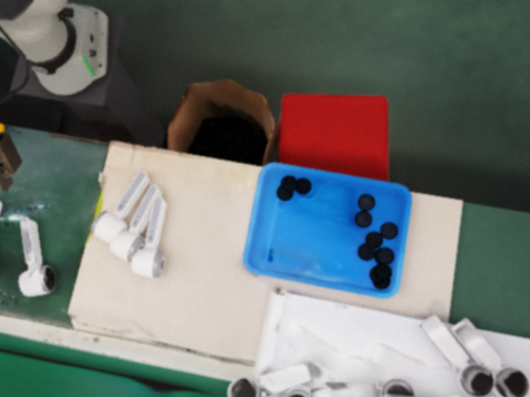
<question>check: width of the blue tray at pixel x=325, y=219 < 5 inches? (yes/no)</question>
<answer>No.</answer>
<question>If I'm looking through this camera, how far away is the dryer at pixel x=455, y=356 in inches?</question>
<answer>42.7</answer>
